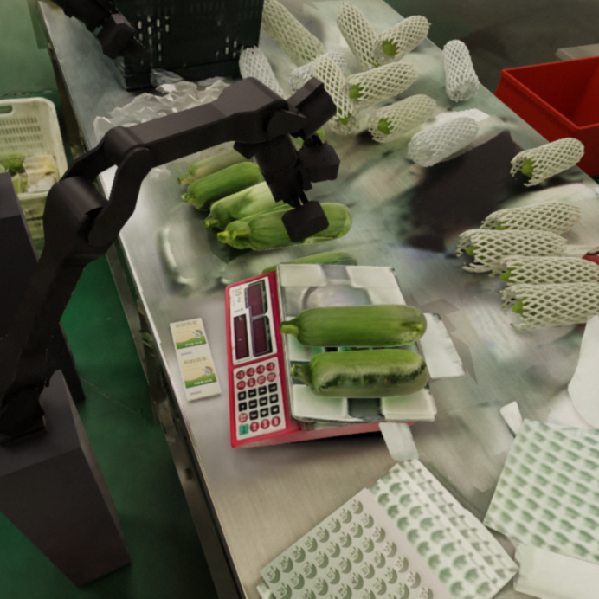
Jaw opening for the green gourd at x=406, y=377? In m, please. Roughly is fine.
0.07

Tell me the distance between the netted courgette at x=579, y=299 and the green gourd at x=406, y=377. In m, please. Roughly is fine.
0.50

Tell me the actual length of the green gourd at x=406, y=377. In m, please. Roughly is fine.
0.19

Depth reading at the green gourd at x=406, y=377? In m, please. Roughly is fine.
0.71

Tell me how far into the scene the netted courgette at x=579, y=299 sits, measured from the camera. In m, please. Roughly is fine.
0.98

